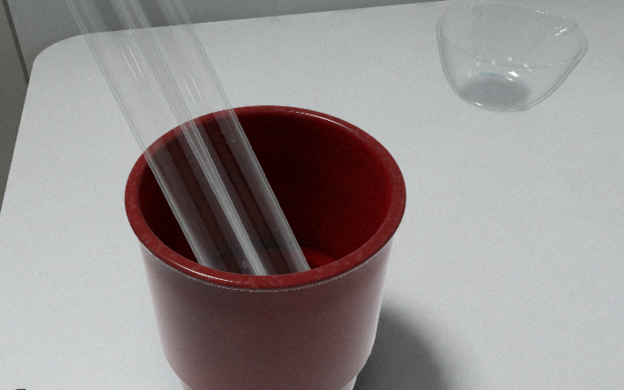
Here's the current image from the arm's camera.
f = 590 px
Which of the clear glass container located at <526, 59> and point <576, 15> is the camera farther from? point <576, 15>
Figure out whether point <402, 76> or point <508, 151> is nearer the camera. point <508, 151>
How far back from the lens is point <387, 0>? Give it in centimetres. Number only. 49.8
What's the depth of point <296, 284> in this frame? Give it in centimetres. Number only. 14.2
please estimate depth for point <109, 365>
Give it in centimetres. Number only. 22.3
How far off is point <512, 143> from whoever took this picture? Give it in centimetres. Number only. 34.5
